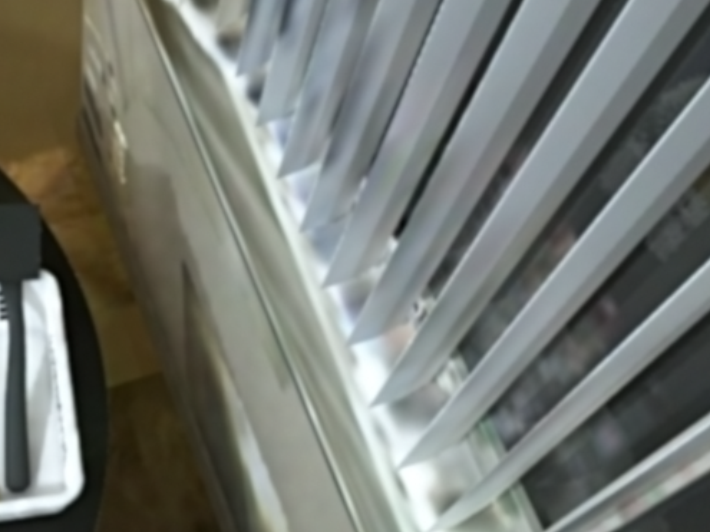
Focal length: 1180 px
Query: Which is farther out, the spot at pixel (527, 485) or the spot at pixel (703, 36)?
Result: The spot at pixel (527, 485)
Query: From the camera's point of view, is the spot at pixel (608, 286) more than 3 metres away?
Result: Nope
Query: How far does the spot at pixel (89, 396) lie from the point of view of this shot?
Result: About 1.45 metres
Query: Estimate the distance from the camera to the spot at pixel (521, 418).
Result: About 1.26 metres
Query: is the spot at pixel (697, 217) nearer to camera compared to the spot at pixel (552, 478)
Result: Yep
